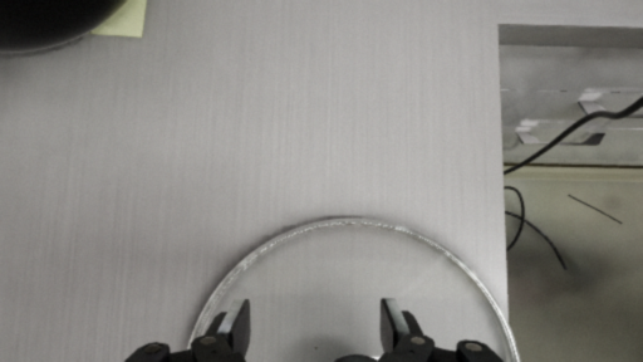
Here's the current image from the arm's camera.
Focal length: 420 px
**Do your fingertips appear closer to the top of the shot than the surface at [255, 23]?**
No.

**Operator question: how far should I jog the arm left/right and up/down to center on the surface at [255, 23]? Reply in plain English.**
The alignment correction needed for the surface at [255, 23] in the gripper's frame is 51 mm to the left and 176 mm up.

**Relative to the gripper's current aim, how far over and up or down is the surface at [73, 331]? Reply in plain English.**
The sideways and vertical offset from the gripper's axis to the surface at [73, 331] is 180 mm to the left and 59 mm down.

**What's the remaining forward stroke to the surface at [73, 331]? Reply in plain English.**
The remaining forward travel before the fingers are even with the surface at [73, 331] is 101 mm.

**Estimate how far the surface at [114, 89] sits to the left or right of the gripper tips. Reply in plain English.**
Compared with the fingertips, the surface at [114, 89] sits off to the side by 162 mm to the left.

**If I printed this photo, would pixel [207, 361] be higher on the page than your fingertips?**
No.

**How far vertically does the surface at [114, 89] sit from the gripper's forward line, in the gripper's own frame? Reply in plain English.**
From the hand camera's perspective, the surface at [114, 89] is offset from the gripper centerline by 120 mm up.

